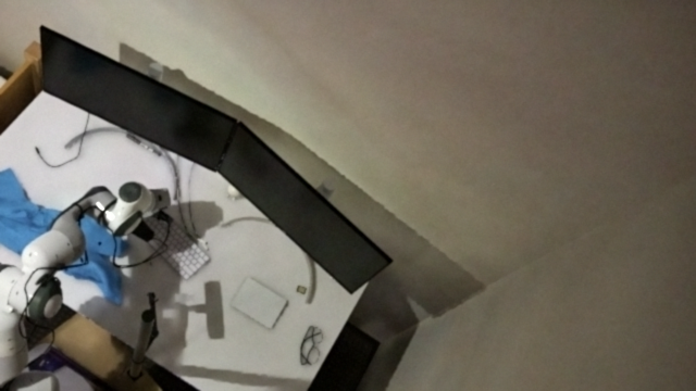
distance the desk monitor seen at 146,95 and the spectacles seen at 312,357 Answer: 1.05 m
Hey, which is nearer the camera, the flat trackpad seen at 260,298 or pixel 683,270? Answer: pixel 683,270
How far does the camera sit from pixel 294,131? Answer: 2.46 m
Is pixel 480,159 more remote from the camera than the spectacles seen at 312,357? True or false? Answer: false
At what distance from the camera does the desk monitor seen at 146,95 appear? Answer: 2.31 m
When you look at this photo, can you tell me which of the two, pixel 283,360 or pixel 413,102, is positioned farther away from the camera that took it? Answer: pixel 283,360
